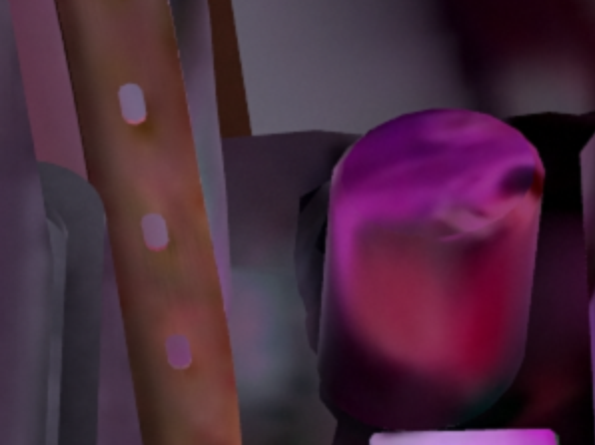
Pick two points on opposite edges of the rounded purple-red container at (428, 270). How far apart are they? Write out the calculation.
Actual span ≈ 7.7 cm
Opposite edges: (325, 259), (532, 281)
Span in the image = √((532 − 325)² + (281 − 259)²) = 208 px
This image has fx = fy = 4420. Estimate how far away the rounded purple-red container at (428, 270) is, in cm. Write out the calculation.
Depth = focal length × actual span ÷ span in the image = 4420 × 7.7 ÷ 208 = 163.6 cm
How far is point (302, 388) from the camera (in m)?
1.68
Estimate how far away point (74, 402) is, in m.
0.72
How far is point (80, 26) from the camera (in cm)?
129.0
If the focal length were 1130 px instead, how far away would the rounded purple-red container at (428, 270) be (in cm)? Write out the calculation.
Depth = focal length × actual span ÷ span in the image = 1130 × 7.7 ÷ 208 = 41.8 cm
